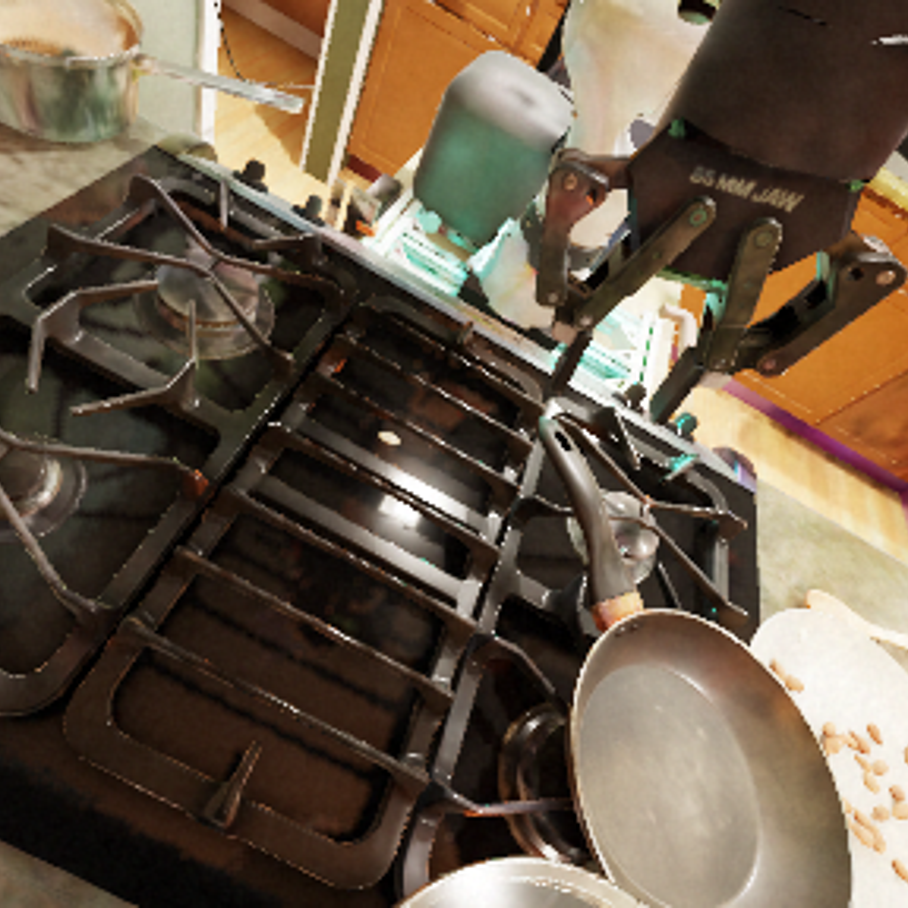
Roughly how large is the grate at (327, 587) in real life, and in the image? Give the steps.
Actual size ~ 45.5 cm
Endpoints: (208, 826), (457, 328)
Size in pixels = sqrt((457 - 208)**2 + (826 - 328)**2) = 557 px
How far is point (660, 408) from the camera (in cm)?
27.0
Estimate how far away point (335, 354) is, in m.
0.48
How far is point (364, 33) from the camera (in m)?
1.75
